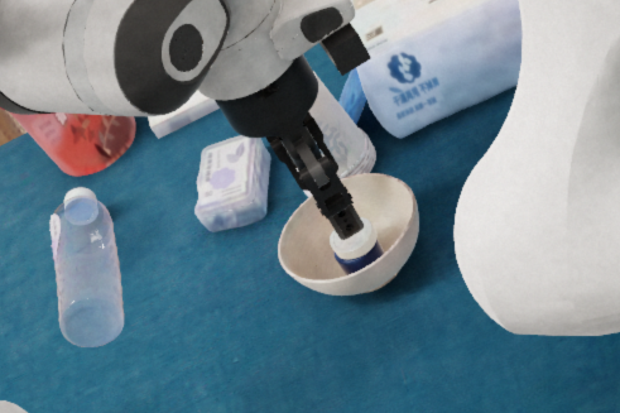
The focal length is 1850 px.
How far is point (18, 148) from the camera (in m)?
1.883
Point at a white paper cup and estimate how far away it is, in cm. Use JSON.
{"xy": [349, 140], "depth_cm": 158.9}
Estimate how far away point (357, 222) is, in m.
1.459
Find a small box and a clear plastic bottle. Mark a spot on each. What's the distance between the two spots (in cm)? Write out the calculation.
Small box: pixel (221, 200), depth: about 162.5 cm
Clear plastic bottle: pixel (77, 249), depth: about 162.2 cm
Difference across the image: about 13.3 cm
Depth difference = 162.5 - 162.2 = 0.3 cm
Straight-line distance = sqrt(difference across the image^2 + depth difference^2) = sqrt(13.3^2 + 0.3^2) = 13.3 cm
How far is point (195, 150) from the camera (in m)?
1.748
